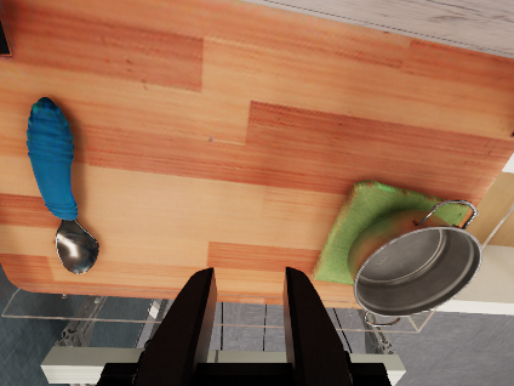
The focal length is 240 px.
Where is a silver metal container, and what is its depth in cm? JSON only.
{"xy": [390, 277], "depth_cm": 22.7}
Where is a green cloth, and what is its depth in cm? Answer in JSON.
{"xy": [361, 208], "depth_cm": 18.8}
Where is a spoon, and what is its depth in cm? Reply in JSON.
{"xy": [53, 154], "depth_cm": 14.8}
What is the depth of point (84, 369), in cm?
27.0
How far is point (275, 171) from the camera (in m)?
0.178
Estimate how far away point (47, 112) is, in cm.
14.3
